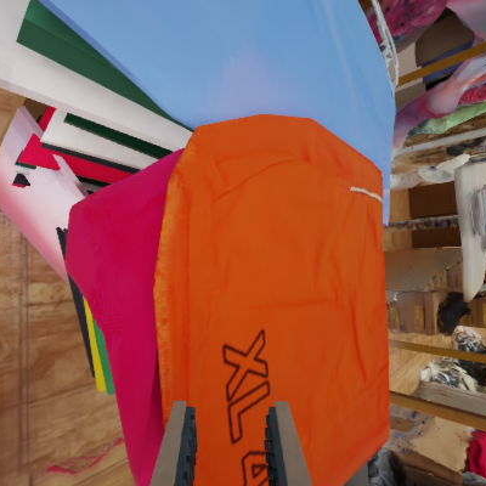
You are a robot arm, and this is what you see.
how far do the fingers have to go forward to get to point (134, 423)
4.2 centimeters.
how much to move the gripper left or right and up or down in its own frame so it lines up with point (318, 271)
7.3 centimeters right, 2.0 centimeters down.
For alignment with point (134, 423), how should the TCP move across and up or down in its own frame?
5.1 centimeters left, 5.4 centimeters down.
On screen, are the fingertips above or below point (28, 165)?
Below.
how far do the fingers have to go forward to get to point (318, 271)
14.9 centimeters.
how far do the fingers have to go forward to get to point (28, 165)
26.8 centimeters.
